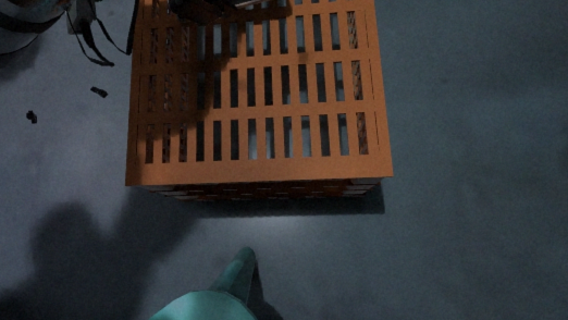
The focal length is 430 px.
Am I right that the spot at (x=289, y=123) is closer to the camera than the orange crate at (x=164, y=71), or not?
(a) No
(b) Yes
Answer: a
Am I right that the spot at (x=199, y=62) is closer to the camera than the spot at (x=553, y=124), or not?
(a) No
(b) Yes
Answer: b
Am I right that the spot at (x=267, y=160) is closer to the camera than the spot at (x=409, y=315), or not?
(a) No
(b) Yes
Answer: b
How far back from the lens is the spot at (x=186, y=57)?
(a) 15.2 in
(b) 32.6 in
Answer: b
Along the viewing direction, how far away is the spot at (x=510, y=123)?
(a) 57.6 in
(b) 32.3 in
Answer: b
